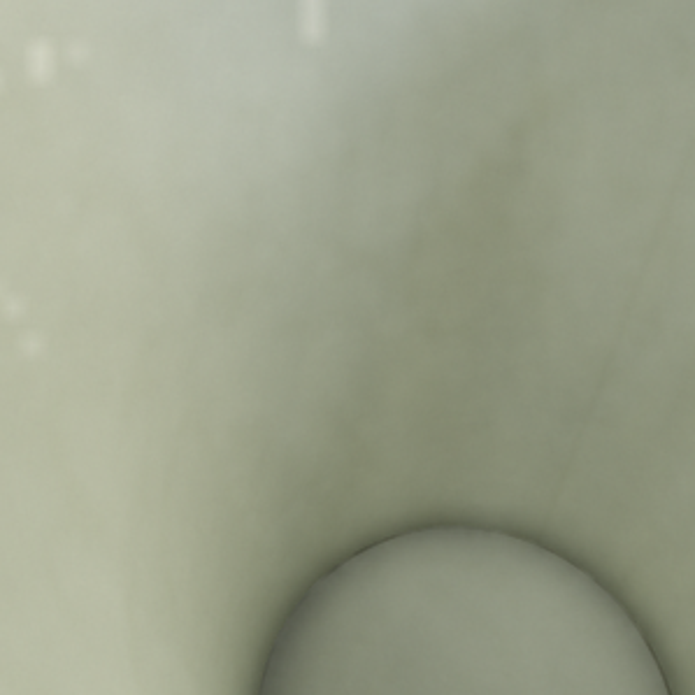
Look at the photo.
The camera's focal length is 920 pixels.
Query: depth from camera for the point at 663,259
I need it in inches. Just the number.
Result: 4.0
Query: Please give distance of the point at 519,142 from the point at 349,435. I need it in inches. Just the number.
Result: 1.9
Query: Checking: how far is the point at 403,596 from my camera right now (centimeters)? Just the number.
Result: 14.1
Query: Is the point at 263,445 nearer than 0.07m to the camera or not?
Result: Nope.
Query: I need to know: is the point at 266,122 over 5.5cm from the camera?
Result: Yep.
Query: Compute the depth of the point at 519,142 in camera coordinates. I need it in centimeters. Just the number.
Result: 9.6
